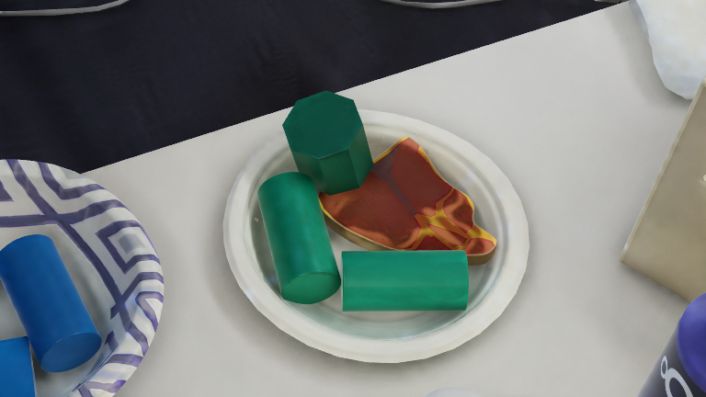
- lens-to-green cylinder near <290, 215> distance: 61.3 centimetres
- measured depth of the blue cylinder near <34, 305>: 57.6 centimetres
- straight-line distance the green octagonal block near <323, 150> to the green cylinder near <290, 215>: 3.6 centimetres
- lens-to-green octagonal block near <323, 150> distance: 61.8 centimetres
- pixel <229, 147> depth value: 67.6 centimetres
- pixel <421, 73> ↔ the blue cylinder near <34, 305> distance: 26.1 centimetres
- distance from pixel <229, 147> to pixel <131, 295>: 12.3 centimetres
